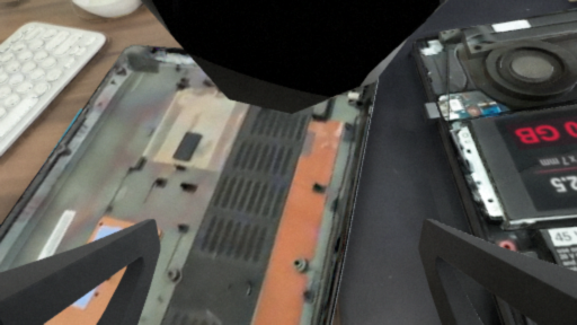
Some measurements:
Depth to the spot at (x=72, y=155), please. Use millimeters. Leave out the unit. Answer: 286
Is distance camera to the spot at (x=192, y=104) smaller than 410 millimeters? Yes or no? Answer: Yes
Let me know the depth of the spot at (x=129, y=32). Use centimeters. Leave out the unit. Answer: 40.7
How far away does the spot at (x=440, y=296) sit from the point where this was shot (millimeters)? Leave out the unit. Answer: 115
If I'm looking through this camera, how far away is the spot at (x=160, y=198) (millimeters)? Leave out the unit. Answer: 253
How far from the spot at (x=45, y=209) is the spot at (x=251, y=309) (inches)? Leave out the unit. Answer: 7.3
